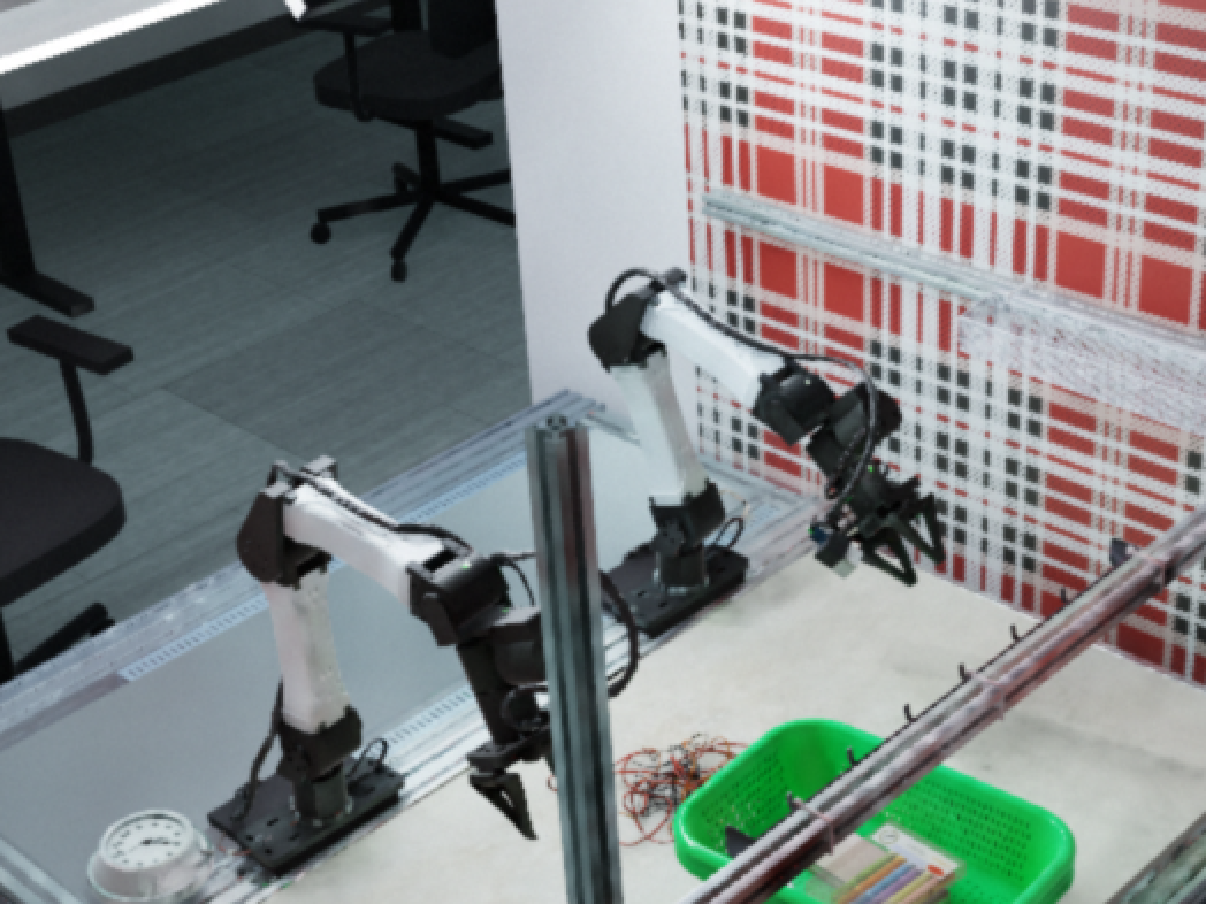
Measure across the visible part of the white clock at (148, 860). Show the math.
True size ≈ 13.7 cm
Endpoints: (90, 860), (214, 860)
Size in the image = 214 − 90 = 124 px
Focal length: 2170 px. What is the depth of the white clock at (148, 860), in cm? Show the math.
Distance = focal length × true size / size in the image = 2170 × 13.7 / 124 = 239.8 cm
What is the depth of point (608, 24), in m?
3.016
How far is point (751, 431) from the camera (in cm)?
313.0
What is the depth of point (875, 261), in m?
2.789
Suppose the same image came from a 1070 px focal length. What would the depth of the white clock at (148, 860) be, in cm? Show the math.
Distance = focal length × true size / size in the image = 1070 × 13.7 / 124 = 118.2 cm
